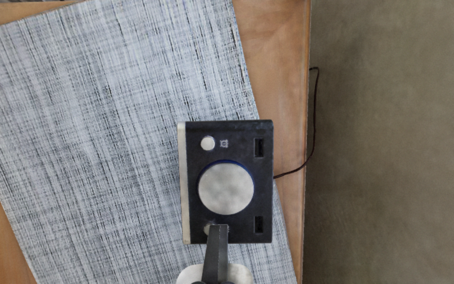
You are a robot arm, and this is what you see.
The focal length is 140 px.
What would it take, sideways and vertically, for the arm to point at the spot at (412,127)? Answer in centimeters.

18.1 cm right and 7.8 cm up

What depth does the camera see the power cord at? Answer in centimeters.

19.5 cm

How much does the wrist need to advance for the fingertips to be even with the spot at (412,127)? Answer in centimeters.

4.1 cm

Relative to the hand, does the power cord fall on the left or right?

right

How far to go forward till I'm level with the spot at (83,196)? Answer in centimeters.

7.2 cm

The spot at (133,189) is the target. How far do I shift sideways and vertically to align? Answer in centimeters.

10.9 cm left and 0.2 cm up

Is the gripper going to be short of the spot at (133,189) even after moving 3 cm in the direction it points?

yes

